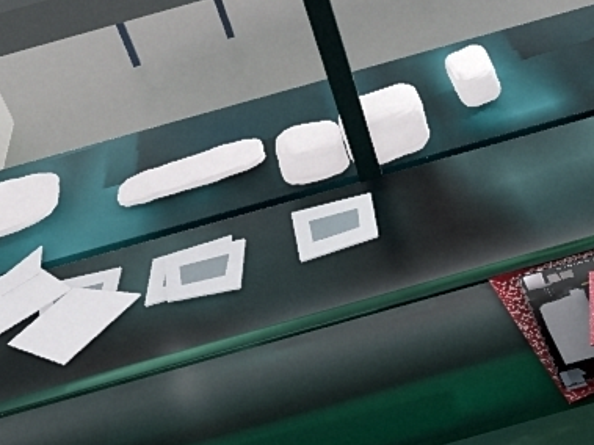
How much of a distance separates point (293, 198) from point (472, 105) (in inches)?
14.42

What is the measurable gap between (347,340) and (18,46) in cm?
86.0

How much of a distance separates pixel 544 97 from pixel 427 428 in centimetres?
79.8

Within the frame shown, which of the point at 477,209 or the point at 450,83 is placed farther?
the point at 450,83

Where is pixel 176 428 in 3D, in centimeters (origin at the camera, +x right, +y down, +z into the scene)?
(-16.1, 28.0, 153.3)

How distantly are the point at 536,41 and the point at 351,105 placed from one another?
519mm

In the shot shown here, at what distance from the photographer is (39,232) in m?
2.081

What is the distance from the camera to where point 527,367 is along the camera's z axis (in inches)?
55.84

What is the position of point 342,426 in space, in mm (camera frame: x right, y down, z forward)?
(60, 264, 1435)

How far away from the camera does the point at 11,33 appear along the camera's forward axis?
808 mm

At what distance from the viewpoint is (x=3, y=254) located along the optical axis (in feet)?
6.733

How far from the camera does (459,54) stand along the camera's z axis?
201.6 cm

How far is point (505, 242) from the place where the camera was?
164.7 centimetres

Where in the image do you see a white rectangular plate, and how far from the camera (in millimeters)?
(201, 274), 1801 millimeters

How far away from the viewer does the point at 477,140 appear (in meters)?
1.902

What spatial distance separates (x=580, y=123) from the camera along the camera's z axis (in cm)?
186.0
